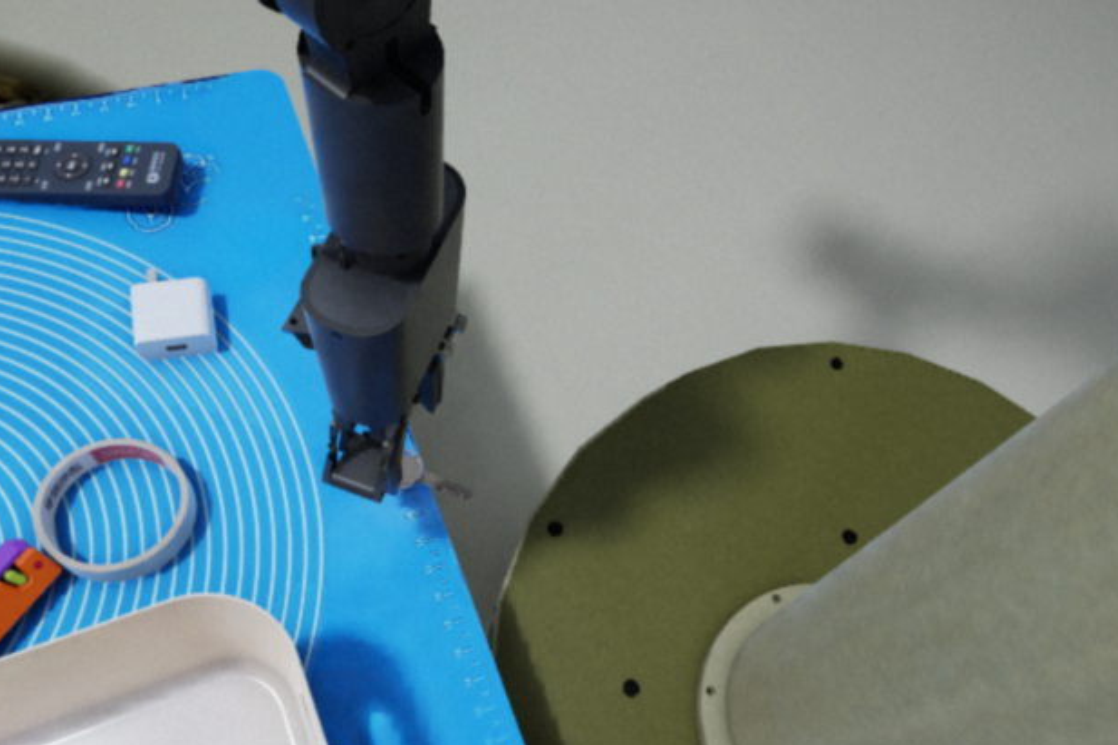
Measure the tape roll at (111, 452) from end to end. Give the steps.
Physical size ≈ 8.8 cm
Endpoints: (82, 447), (145, 574)
Apparent size = √((145 − 82)² + (574 − 447)²) = 142 px
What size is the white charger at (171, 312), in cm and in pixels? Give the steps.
Physical size ≈ 5.1 cm
Endpoints: (168, 281), (177, 356)
Apparent size = √((177 − 168)² + (356 − 281)²) = 76 px
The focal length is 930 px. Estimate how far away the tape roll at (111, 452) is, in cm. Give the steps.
Distance from the camera = focal length × physical size / apparent size = 930 × 8.8 / 142 = 57.6 cm
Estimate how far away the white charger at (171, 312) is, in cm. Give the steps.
Distance from the camera = focal length × physical size / apparent size = 930 × 5.1 / 76 = 62.4 cm
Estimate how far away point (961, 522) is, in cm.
37.5
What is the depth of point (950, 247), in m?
1.374
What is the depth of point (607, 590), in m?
0.692
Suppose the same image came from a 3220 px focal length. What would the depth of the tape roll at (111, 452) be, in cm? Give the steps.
Distance from the camera = focal length × physical size / apparent size = 3220 × 8.8 / 142 = 199.5 cm
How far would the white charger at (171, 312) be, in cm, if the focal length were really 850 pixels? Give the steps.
Distance from the camera = focal length × physical size / apparent size = 850 × 5.1 / 76 = 57.0 cm
